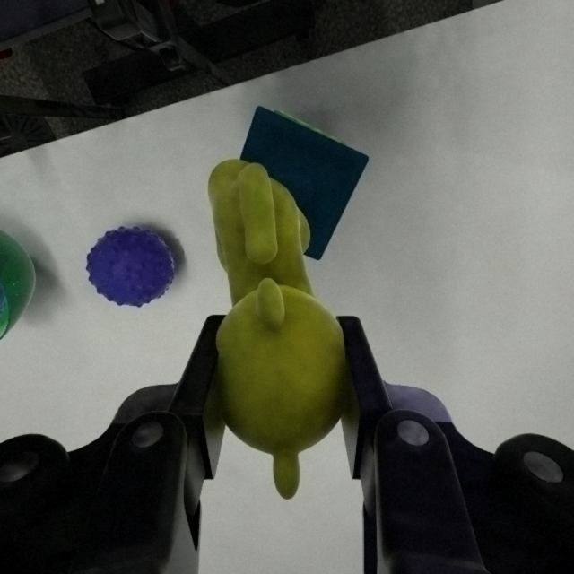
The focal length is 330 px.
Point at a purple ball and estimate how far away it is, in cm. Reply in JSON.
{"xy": [145, 255], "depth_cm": 32.8}
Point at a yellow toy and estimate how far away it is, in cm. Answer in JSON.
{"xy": [284, 412], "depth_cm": 7.1}
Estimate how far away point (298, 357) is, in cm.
7.2
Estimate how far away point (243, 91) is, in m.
0.323
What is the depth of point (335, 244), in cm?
38.8
